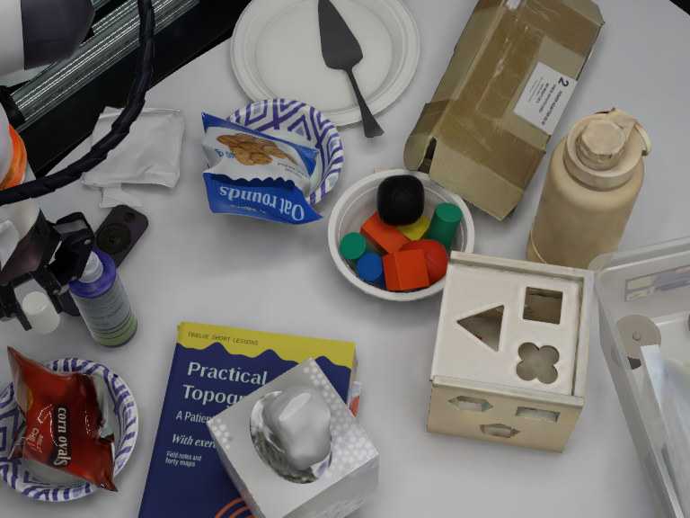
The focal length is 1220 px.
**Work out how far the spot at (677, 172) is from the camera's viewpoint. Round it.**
The estimated depth of the spot at (677, 172) from the camera is 1.4 meters.

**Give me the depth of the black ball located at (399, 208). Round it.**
Relative to the camera, the black ball located at (399, 208) sits at a depth of 1.3 meters.

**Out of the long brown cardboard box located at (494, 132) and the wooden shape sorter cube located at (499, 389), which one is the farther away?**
Comparing the wooden shape sorter cube located at (499, 389) and the long brown cardboard box located at (494, 132), the more distant object is the long brown cardboard box.

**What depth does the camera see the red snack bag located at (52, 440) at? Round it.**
Seen from the camera, the red snack bag located at (52, 440) lies at a depth of 1.2 meters.

